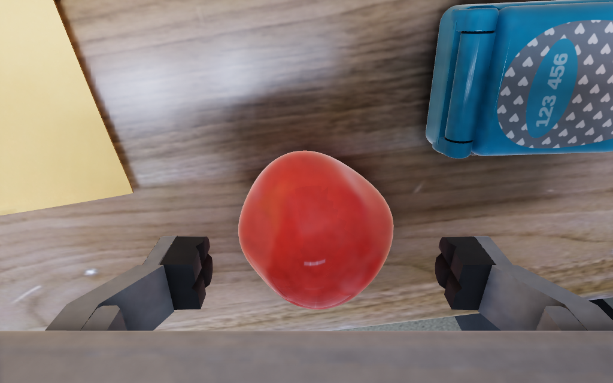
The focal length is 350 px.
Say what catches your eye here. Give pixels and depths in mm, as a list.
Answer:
- red rounded fruit (297, 242): 107 mm

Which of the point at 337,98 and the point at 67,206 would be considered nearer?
the point at 337,98

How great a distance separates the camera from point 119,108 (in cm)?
14.1

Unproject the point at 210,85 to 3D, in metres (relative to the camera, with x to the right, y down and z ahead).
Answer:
(-0.038, -0.042, 0.137)

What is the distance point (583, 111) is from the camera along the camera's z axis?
0.375 ft

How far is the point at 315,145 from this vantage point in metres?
0.150

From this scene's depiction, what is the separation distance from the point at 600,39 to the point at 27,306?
0.916 ft

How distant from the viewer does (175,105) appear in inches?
5.54

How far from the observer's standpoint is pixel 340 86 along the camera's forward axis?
0.138 meters

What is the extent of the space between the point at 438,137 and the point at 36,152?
16.5 cm

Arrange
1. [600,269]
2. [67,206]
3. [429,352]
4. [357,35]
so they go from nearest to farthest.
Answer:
1. [429,352]
2. [357,35]
3. [67,206]
4. [600,269]

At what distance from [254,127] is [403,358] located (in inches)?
4.27

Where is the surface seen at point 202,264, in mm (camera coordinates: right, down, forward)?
(-34, 24, 112)

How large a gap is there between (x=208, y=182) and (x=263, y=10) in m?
0.075

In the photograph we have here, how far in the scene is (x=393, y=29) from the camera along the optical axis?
12.9cm

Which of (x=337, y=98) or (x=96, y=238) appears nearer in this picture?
(x=337, y=98)

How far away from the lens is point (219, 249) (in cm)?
17.4

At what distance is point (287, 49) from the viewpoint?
0.132 meters
